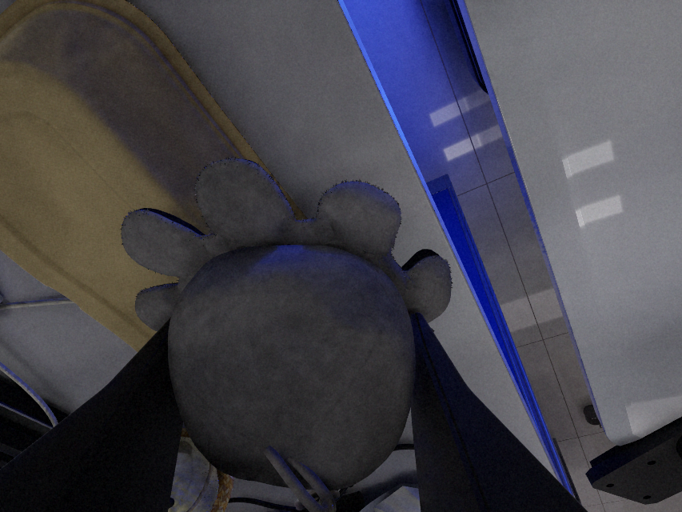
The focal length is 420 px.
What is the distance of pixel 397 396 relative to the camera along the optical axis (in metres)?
0.086

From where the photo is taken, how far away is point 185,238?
0.345 feet

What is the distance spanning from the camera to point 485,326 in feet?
0.839

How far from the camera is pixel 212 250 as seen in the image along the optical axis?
10.5 centimetres

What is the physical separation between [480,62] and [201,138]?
0.404ft

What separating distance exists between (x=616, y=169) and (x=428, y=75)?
2.463ft

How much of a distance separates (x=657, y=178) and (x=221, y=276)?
20.5 centimetres

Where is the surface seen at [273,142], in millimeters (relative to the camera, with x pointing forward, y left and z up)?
(192, 31, 51)

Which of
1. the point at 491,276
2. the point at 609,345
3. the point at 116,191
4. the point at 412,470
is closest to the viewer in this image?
the point at 116,191

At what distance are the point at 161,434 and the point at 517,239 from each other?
111.8 centimetres

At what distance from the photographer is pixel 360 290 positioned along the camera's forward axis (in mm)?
84

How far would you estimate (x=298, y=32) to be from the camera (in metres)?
0.165

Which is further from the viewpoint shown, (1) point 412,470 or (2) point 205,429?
(1) point 412,470

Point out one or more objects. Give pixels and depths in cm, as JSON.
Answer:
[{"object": "white cable", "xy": [49, 414], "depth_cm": 29.5}]

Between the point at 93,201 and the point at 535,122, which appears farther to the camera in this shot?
the point at 535,122

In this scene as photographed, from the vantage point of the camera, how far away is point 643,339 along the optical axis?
0.844 feet

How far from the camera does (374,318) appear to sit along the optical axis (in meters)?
0.081

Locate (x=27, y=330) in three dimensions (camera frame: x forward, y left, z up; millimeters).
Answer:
(272, 202, -48)
